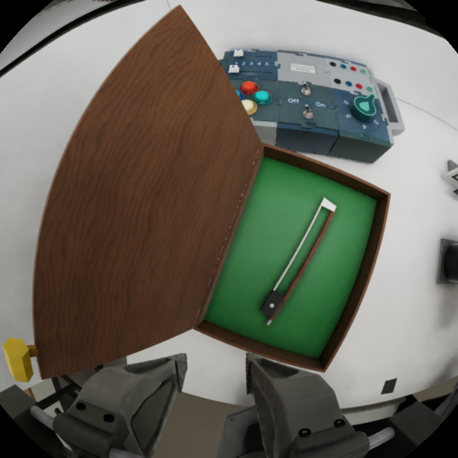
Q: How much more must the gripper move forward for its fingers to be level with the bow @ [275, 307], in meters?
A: In the gripper's forward direction, the gap from the tips to the bow @ [275, 307] measures 0.155 m.
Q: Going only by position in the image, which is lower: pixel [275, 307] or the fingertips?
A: In the image, the fingertips appear lower than pixel [275, 307].
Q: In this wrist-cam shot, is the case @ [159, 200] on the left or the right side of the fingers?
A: From the hand's current position, the case @ [159, 200] is to the left.
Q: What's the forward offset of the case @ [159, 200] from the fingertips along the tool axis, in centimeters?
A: The forward distance from the fingertips along the gripper's pointing direction to the case @ [159, 200] is 1.6 cm.
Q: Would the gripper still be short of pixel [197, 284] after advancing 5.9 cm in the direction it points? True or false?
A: True.
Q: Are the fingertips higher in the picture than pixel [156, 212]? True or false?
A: False.
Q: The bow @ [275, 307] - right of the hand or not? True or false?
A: True.
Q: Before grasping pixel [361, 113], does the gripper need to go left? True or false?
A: False.
